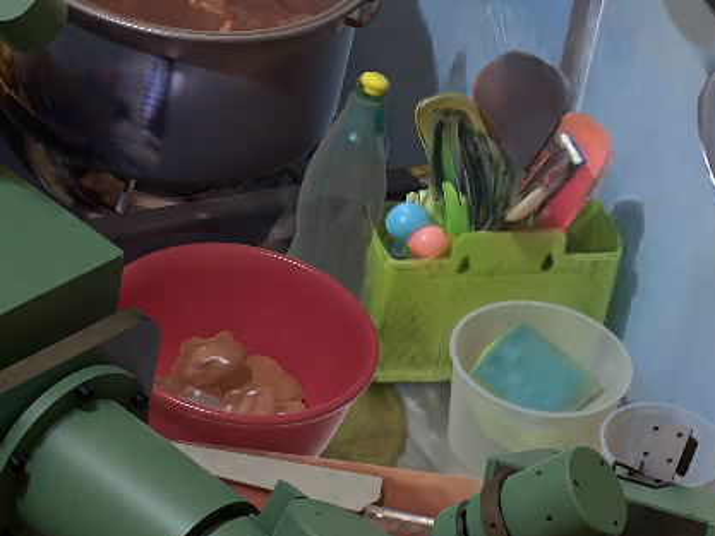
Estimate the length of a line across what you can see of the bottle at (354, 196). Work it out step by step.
True size ≈ 6.0 cm
Edge pixels: (302, 185), (384, 203)
Size in the image = sqrt((384 - 302)^2 + (203 - 185)^2) = 84 px
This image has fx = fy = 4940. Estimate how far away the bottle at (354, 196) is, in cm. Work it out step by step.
Depth = focal length * true size / size in the image = 4940 * 6.0 / 84 = 352.9 cm
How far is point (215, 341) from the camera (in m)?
3.503
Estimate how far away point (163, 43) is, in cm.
354.7
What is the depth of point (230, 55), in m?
3.563
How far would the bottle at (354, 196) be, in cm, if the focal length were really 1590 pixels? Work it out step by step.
Depth = focal length * true size / size in the image = 1590 * 6.0 / 84 = 113.6 cm
